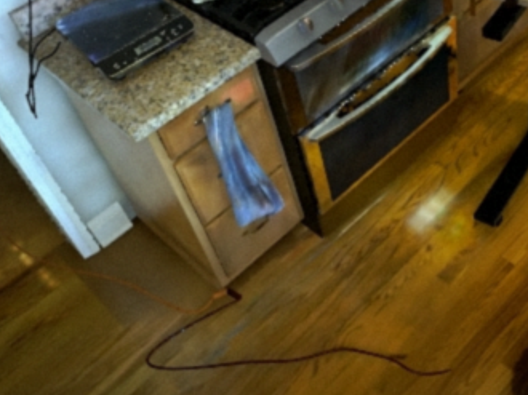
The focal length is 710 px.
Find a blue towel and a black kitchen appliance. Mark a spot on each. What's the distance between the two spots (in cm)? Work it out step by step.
Blue towel: at (242, 170), depth ≈ 208.6 cm
Black kitchen appliance: at (128, 43), depth ≈ 195.2 cm
Difference across the image ≈ 45.8 cm
Depth difference = 208.6 − 195.2 = 13.4 cm
Distance = √(difference across the image² + depth difference²) = √(45.8² + 13.4²) = 47.7 cm
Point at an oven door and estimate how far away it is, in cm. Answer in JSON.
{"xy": [416, 11], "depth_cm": 234.6}
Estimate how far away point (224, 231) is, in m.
2.23
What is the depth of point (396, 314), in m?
2.34
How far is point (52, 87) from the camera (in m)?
2.30
